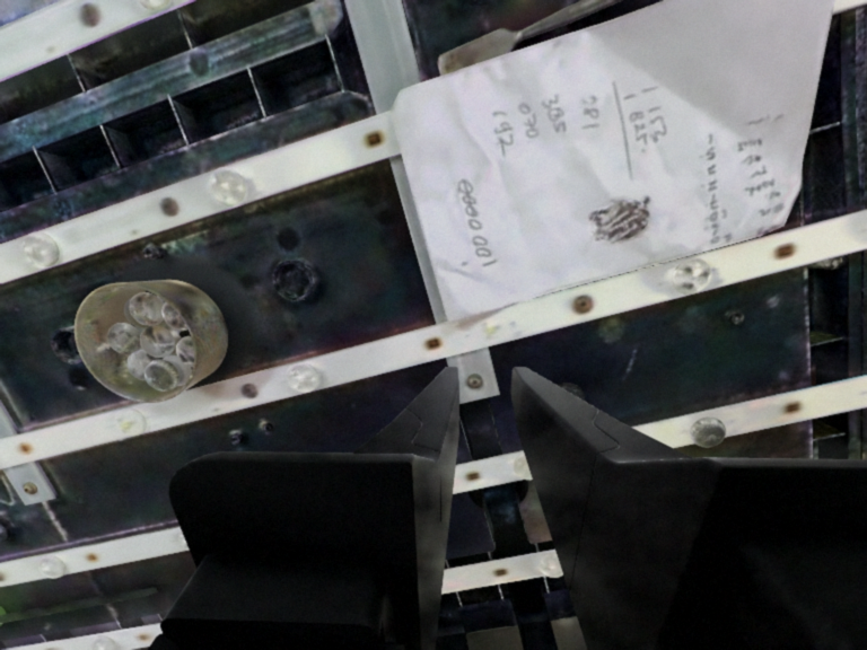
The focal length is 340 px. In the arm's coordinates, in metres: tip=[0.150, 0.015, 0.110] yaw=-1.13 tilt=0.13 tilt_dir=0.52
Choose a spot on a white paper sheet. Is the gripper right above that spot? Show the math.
White paper sheet: at (525, 194)
Spot straight below the gripper: (474, 341)
Error right in the picture ≈ 0.019 m
Error up in the picture ≈ 0.064 m
Picture right, in the arm's axes = (cos(yaw), sin(yaw)) = (cos(-1.13), sin(-1.13)) = (0.427, -0.904)
Picture up, in the arm's axes = (-sin(yaw), cos(yaw)) = (0.904, 0.427)
Move = error right · picture right + error up · picture up = 0.019 · (0.427, -0.904) + 0.064 · (0.904, 0.427) = (0.066, 0.010) m
New position = tip + move = (0.150, 0.015) + (0.066, 0.010) = (0.216, 0.025) m
Length of the move = √(0.066² + 0.010²) = 0.067 m
Lined up (within 0.02 m)? 0.067 ≥ 0.02, so no
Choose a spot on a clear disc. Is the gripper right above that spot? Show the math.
Clear disc: at (166, 370)
Spot straight below the gripper: (474, 341)
Error right in the picture ≈ -0.142 m
Error up in the picture ≈ -0.010 m
Picture right, in the arm's axes = (cos(yaw), sin(yaw)) = (cos(-1.13), sin(-1.13)) = (0.427, -0.904)
Picture up, in the arm's axes = (-sin(yaw), cos(yaw)) = (0.904, 0.427)
Move = error right · picture right + error up · picture up = -0.142 · (0.427, -0.904) + (-0.010) · (0.904, 0.427) = (-0.070, 0.124) m
New position = tip + move = (0.150, 0.015) + (-0.070, 0.124) = (0.080, 0.139) m
Length of the move = √((-0.070)² + 0.124²) = 0.142 m
Lined up (within 0.02 m)? 0.142 ≥ 0.02, so no
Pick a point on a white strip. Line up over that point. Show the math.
White strip: at (460, 581)
Spot straight below the gripper: (474, 341)
Error right in the picture ≈ -0.007 m
Error up in the picture ≈ -0.145 m
Picture right, in the arm's axes = (cos(yaw), sin(yaw)) = (cos(-1.13), sin(-1.13)) = (0.427, -0.904)
Picture up, in the arm's axes = (-sin(yaw), cos(yaw)) = (0.904, 0.427)
Move = error right · picture right + error up · picture up = -0.007 · (0.427, -0.904) + (-0.145) · (0.904, 0.427) = (-0.134, -0.056) m
New position = tip + move = (0.150, 0.015) + (-0.134, -0.056) = (0.016, -0.041) m
Length of the move = √((-0.134)² + (-0.056)²) = 0.145 m
Lined up to begin with (within 0.02 m)? 0.145 ≥ 0.02, so no
